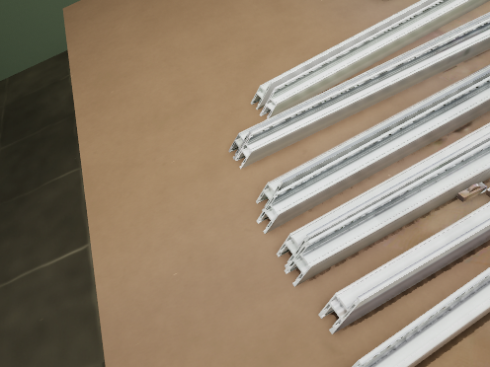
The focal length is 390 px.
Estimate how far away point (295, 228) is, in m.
0.714
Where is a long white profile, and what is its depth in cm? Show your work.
Pixel: (398, 350)
Edges: (423, 314), (444, 344)
Span in the image = sqrt((444 - 423)^2 + (344 - 314)^2) = 37 px
True span: about 4.9 cm
Depth = focal length * true span / span in the image = 390 * 4.9 / 37 = 51.6 cm
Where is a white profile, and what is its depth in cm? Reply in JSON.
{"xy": [453, 182], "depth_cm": 64.3}
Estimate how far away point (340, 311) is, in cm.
57.7
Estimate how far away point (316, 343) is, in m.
0.579
